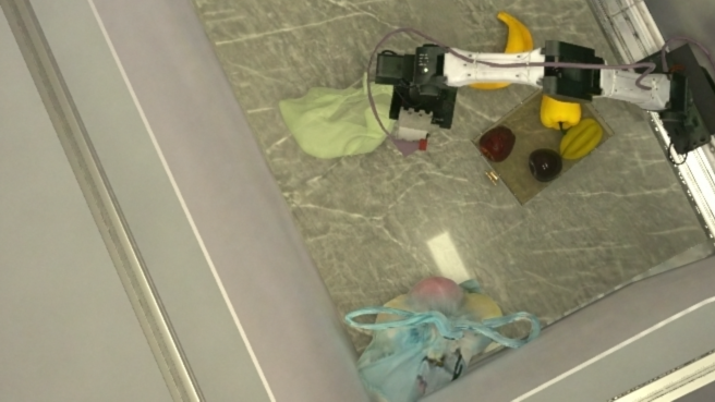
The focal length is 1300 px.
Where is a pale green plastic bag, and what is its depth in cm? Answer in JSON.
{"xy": [315, 131], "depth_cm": 243.2}
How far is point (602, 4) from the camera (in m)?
2.582
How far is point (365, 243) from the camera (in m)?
2.540
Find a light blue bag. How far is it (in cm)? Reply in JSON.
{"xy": [444, 312], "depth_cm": 241.5}
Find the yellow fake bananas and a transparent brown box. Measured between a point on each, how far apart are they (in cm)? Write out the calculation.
Yellow fake bananas: pixel (523, 38), depth ~ 251.4 cm
Transparent brown box: pixel (540, 133), depth ~ 248.7 cm
Offset in the image plane ~ 18.4 cm
Depth offset = 251.4 - 248.7 = 2.7 cm
Total distance = sqrt(offset in the image plane**2 + depth offset**2) = sqrt(18.4**2 + 2.7**2) = 18.6 cm
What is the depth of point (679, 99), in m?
2.389
